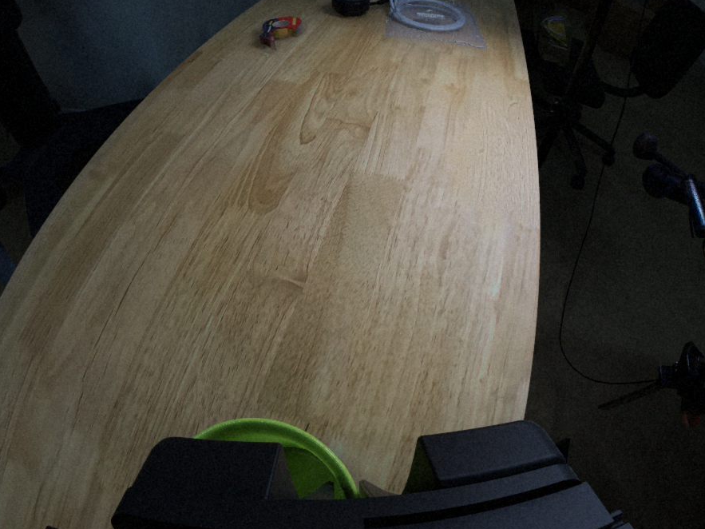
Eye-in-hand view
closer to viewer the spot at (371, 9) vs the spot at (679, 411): The spot at (371, 9)
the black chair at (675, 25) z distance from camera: 0.752m
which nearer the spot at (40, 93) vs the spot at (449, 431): The spot at (449, 431)
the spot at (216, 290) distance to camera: 0.277m
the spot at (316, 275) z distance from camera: 0.285m
